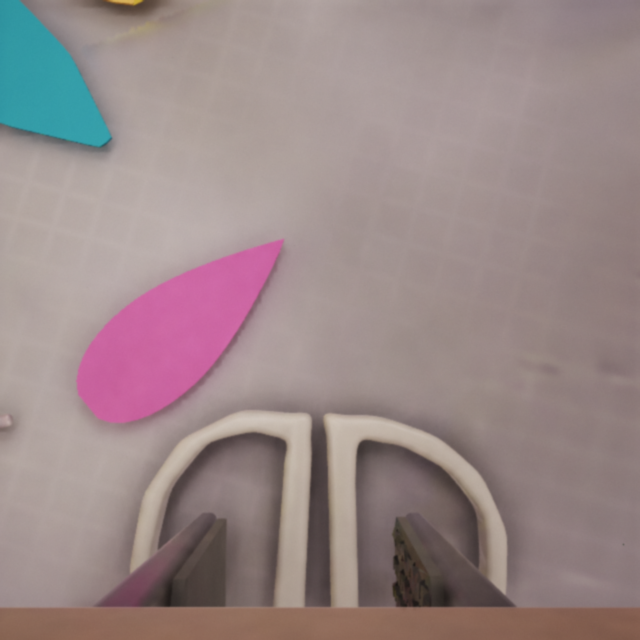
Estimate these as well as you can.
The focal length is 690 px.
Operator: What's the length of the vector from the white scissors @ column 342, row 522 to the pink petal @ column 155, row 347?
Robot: ~0.063 meters
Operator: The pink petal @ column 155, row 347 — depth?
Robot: ~0.174 meters
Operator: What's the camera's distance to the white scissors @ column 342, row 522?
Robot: ~0.162 meters
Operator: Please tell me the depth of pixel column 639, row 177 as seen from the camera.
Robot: ~0.181 meters
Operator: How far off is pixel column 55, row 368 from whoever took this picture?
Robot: ~0.177 meters
